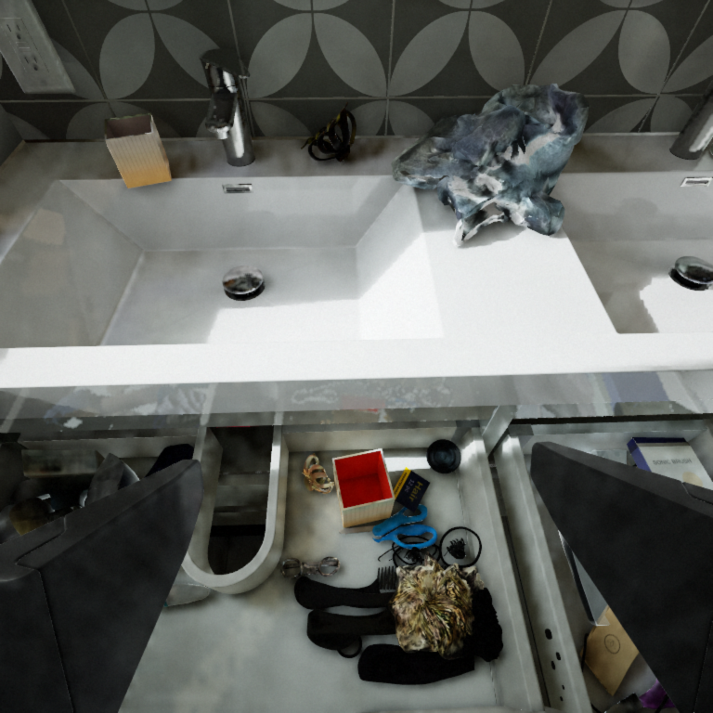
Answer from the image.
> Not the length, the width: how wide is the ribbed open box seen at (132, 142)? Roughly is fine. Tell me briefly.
8 cm wide.
